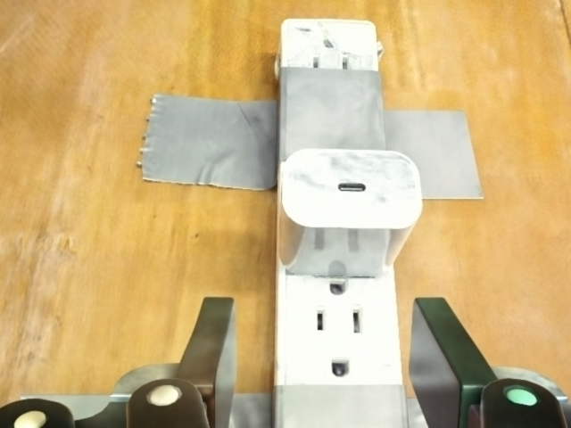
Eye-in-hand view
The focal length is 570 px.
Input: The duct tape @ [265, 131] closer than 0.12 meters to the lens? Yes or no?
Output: no
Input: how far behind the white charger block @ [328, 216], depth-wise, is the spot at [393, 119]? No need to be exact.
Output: 0.10 meters
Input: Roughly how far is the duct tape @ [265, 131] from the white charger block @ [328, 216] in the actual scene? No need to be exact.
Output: 0.10 meters
